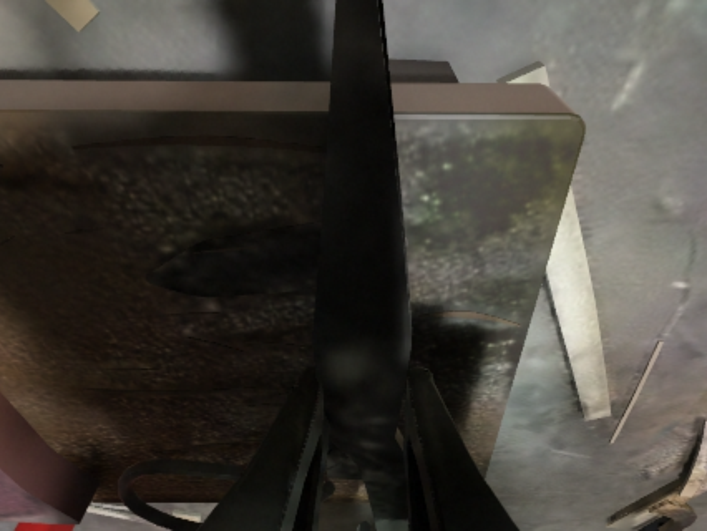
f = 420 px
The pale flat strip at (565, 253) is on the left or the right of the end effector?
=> right
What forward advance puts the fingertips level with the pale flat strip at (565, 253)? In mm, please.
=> 107
